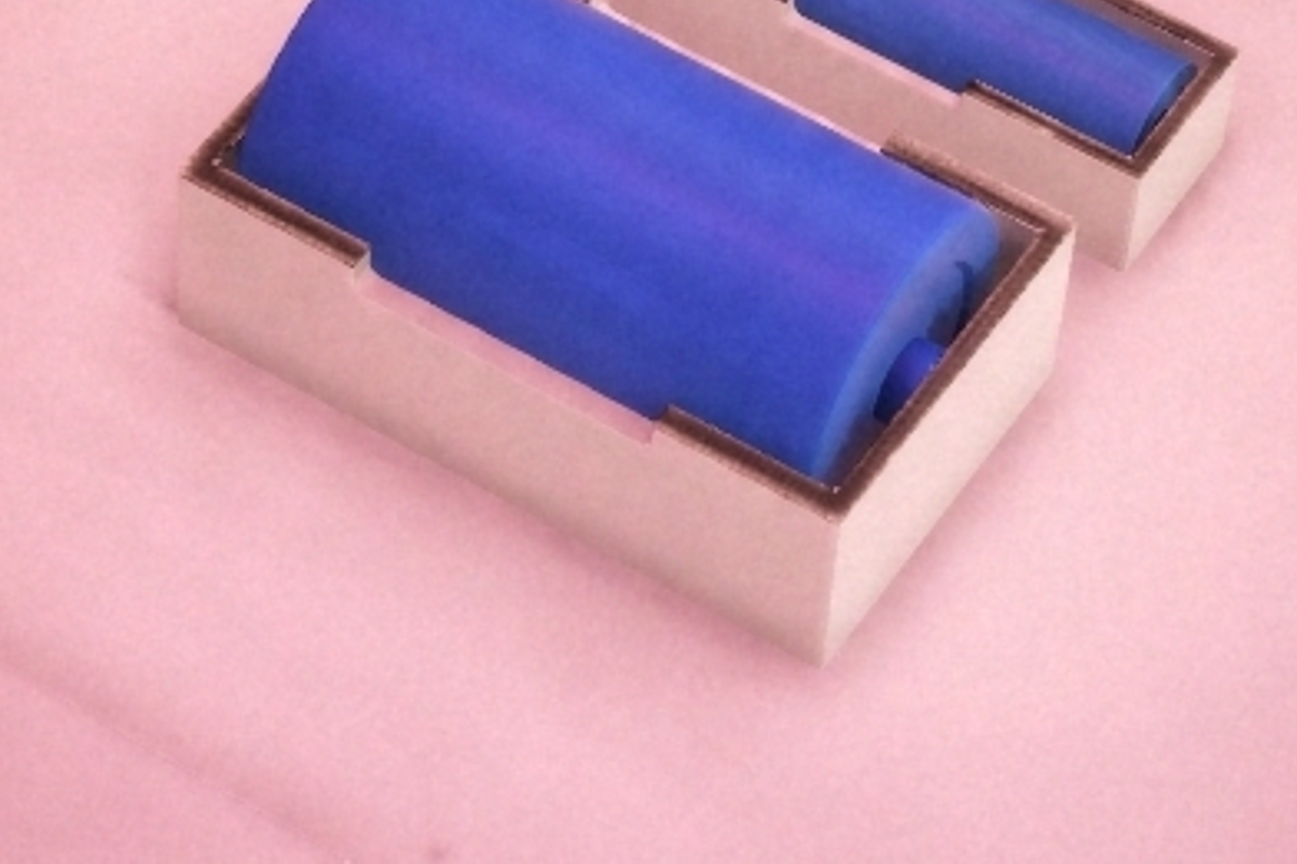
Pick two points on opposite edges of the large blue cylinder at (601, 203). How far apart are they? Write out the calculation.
Physical size ≈ 6.1 cm
Edges: (285, 42), (929, 370)
Size in pixels = √((929 - 285)² + (370 - 42)²) = 723 px
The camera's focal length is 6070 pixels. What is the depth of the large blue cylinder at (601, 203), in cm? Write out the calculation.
Distance = focal length × physical size / size in pixels = 6070 × 6.1 / 723 = 51.2 cm
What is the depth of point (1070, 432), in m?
0.530
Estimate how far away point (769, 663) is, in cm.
51.2
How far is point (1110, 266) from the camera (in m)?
0.543
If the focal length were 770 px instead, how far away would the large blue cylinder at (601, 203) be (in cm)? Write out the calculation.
Distance = focal length × physical size / size in pixels = 770 × 6.1 / 723 = 6.5 cm
